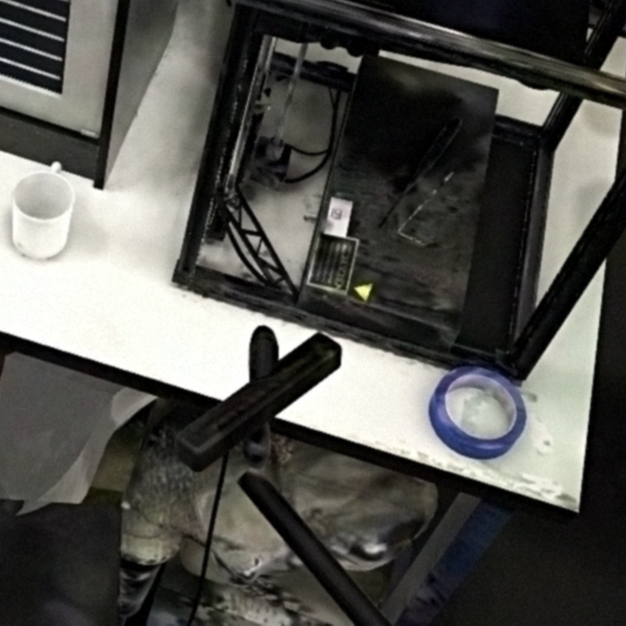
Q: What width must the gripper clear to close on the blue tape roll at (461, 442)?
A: 0.3 feet
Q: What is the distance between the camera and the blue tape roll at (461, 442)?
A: 4.9 feet
